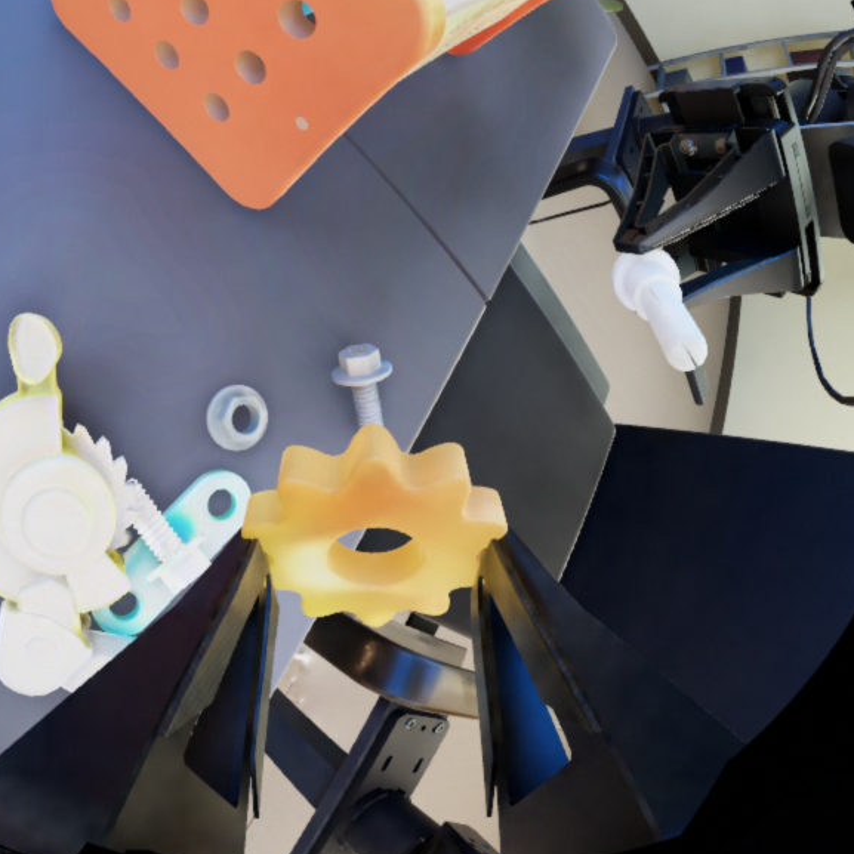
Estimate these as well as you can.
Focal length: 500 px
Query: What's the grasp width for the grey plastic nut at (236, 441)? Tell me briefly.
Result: Around 3.3 cm, I'd say.
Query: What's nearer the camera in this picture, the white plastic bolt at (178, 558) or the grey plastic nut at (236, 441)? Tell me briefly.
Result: The white plastic bolt is nearer the lens.
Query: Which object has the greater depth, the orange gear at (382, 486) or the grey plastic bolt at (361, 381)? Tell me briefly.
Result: The grey plastic bolt.
